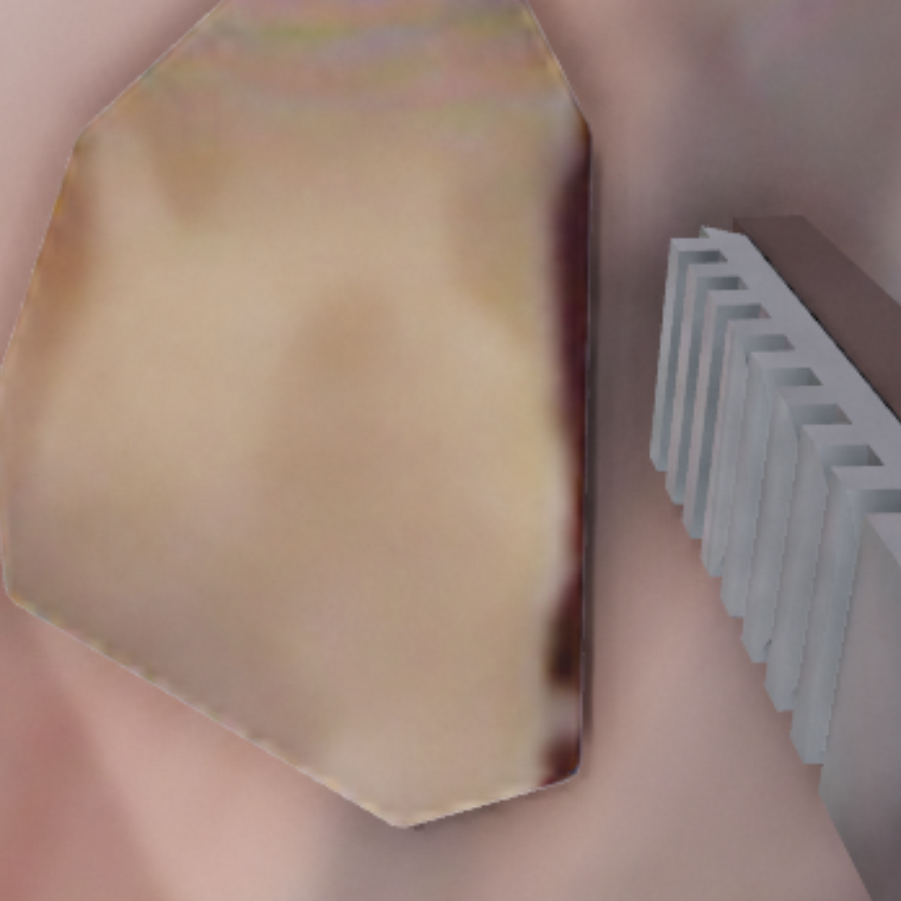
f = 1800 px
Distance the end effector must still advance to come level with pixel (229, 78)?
Approx. 10 mm.
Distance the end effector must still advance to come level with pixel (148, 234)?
Approx. 7 mm.
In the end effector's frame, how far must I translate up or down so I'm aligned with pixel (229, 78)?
Up: 12 mm.
